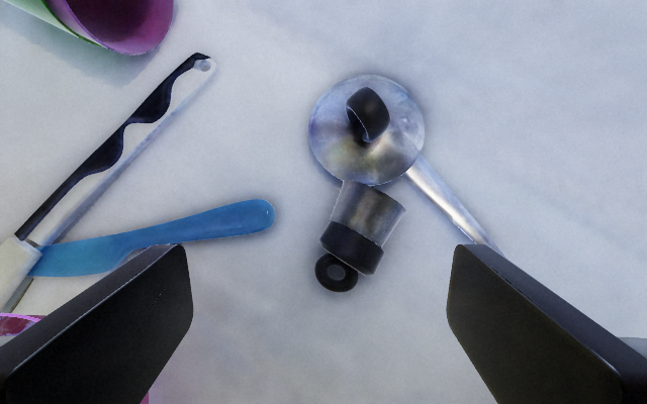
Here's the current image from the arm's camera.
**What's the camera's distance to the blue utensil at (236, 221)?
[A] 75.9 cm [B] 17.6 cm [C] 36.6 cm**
B

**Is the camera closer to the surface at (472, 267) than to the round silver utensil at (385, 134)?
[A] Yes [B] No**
A

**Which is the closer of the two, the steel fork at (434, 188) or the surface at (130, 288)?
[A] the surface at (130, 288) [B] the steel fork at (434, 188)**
A

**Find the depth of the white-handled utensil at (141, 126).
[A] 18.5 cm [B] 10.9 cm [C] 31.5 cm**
A

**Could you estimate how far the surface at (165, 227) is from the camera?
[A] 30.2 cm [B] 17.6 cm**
B

